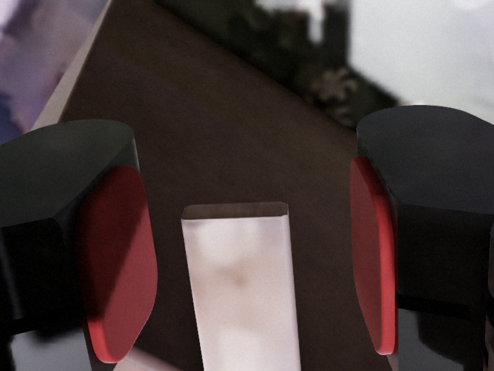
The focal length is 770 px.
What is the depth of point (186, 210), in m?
0.174
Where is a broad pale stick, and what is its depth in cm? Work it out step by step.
Location: (244, 257)
Edges: (191, 292), (294, 284)
Size in the image = √((294 - 191)² + (292 - 284)²) = 103 px
Physical size ≈ 2.4 cm
Distance from the camera = focal length × physical size / size in the image = 770 × 2.4 / 103 = 17.9 cm
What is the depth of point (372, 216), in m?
0.134
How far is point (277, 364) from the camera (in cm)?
18.8
